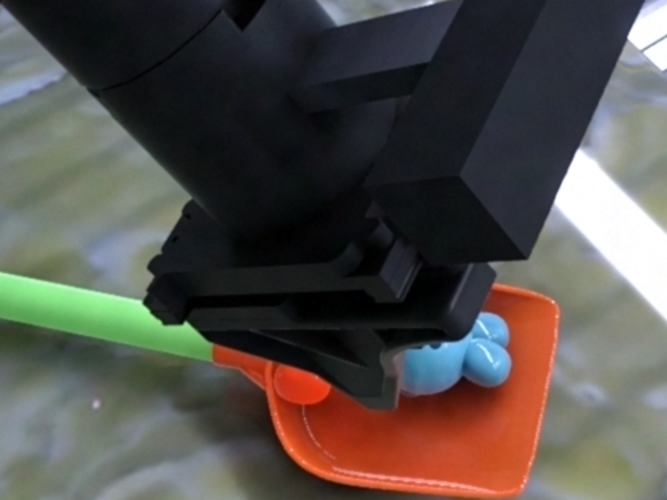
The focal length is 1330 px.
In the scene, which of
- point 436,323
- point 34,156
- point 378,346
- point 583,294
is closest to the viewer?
point 436,323

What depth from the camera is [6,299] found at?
56.3 centimetres

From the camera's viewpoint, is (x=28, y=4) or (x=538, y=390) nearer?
(x=28, y=4)

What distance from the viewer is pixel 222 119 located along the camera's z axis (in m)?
0.31

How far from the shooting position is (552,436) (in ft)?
1.82

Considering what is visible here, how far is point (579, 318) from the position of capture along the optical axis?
584mm

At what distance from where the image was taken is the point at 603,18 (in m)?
0.28

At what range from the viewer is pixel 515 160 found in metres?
0.25

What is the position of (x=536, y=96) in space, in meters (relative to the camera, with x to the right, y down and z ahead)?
(0.040, -0.030, 0.260)

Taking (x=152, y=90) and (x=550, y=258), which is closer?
(x=152, y=90)

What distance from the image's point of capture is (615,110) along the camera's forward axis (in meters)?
0.64

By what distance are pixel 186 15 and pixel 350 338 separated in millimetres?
125

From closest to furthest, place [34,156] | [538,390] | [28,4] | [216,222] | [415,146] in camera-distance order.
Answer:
[415,146]
[28,4]
[216,222]
[538,390]
[34,156]

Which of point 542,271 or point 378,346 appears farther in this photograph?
point 542,271

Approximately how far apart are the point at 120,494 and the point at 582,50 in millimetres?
337

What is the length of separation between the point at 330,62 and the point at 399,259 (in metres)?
0.05

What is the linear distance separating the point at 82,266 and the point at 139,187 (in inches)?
1.90

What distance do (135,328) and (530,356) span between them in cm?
16.2

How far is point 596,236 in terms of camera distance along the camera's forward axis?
606mm

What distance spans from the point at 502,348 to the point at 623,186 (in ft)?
0.45

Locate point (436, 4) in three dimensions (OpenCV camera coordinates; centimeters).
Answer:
(2.3, -5.4, 29.2)

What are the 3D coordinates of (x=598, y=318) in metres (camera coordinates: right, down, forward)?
(0.116, 0.030, 0.584)

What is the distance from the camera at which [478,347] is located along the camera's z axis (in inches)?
20.53
